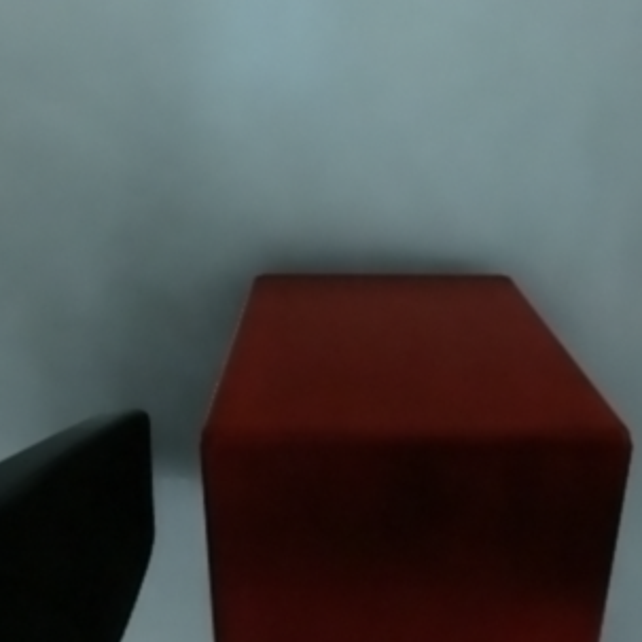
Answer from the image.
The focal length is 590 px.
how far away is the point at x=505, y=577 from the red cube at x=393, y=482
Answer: 2.0 centimeters
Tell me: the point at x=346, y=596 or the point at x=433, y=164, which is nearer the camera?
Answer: the point at x=346, y=596
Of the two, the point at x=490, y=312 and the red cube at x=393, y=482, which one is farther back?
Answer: the point at x=490, y=312
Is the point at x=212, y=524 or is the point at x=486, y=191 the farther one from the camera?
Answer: the point at x=486, y=191
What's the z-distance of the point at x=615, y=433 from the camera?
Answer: 6.8 centimeters
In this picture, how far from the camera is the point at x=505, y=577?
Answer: 7.7 centimeters
